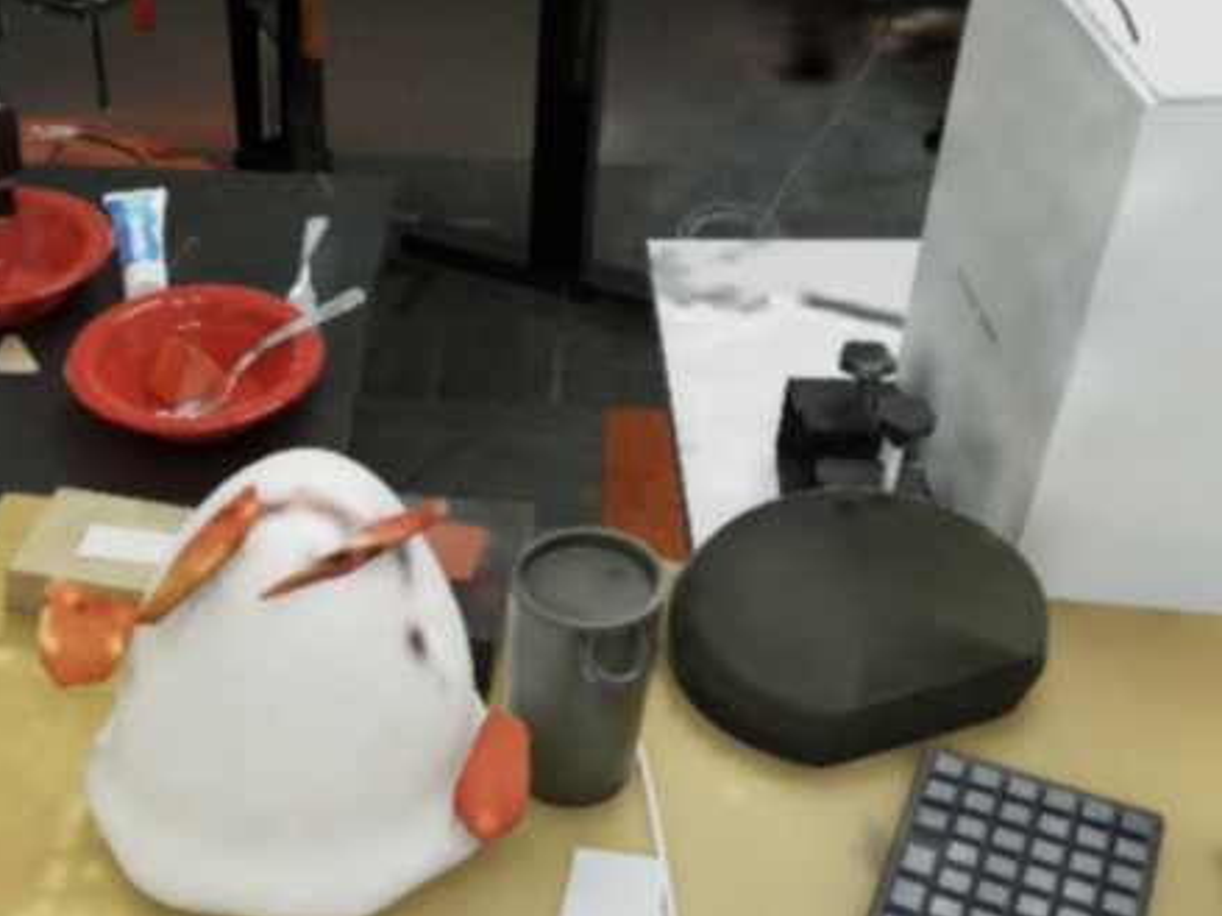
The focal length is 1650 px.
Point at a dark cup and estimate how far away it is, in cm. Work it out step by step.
Position in the image: (555, 680)
Edges: (577, 807), (591, 526)
Span in the image = √((591 - 577)² + (807 - 526)²) = 281 px
Real span ≈ 15.0 cm
Depth = focal length · real span / span in the image = 1650 · 15.0 / 281 = 88.1 cm
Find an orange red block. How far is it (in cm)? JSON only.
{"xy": [190, 377], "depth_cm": 117.7}
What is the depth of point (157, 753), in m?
0.777
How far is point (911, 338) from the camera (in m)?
1.223
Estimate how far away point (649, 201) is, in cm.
287.2
